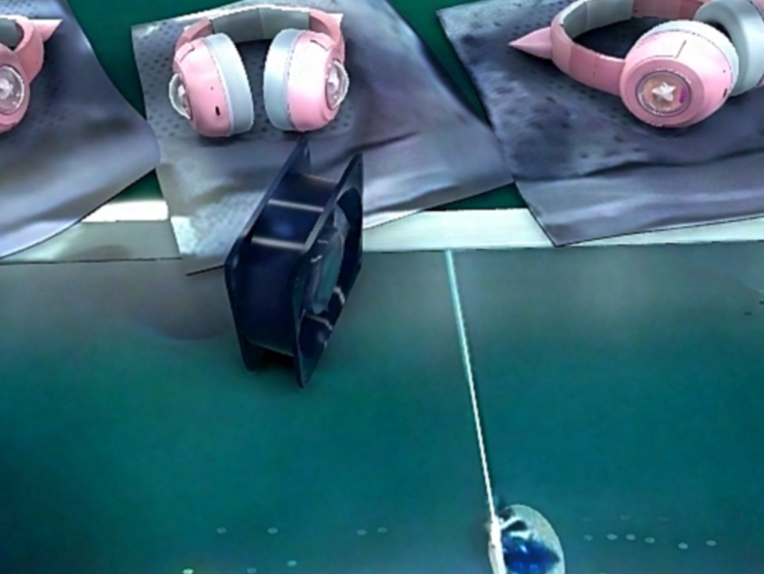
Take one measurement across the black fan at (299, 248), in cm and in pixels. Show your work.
True span ≈ 14.2 cm
Endpoints: (246, 366), (331, 179)
Apparent span = √((331 − 246)² + (366 − 179)²) = 205 px
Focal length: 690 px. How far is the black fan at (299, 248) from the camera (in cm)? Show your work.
Distance from the camera = focal length × true span ÷ apparent span = 690 × 14.2 ÷ 205 = 47.8 cm
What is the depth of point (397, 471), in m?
0.445
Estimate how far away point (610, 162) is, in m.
0.604
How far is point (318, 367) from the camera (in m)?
0.495
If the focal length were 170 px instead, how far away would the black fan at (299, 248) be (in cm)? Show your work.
Distance from the camera = focal length × true span ÷ apparent span = 170 × 14.2 ÷ 205 = 11.8 cm
